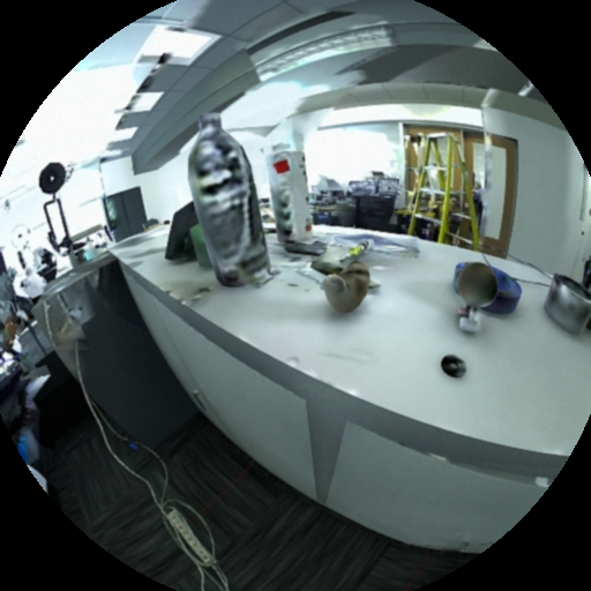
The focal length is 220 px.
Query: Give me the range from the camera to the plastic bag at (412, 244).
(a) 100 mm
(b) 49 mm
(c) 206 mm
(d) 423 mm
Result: (d)
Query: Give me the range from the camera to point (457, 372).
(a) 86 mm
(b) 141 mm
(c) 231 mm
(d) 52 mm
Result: (b)
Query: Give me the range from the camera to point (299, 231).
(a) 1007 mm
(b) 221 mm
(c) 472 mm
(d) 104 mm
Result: (c)
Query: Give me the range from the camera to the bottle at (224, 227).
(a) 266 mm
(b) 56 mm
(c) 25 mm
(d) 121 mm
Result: (a)
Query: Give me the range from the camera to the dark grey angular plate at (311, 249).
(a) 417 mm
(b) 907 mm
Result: (a)
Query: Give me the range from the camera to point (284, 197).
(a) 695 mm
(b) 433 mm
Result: (b)
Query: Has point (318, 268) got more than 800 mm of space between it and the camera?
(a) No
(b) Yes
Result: (a)
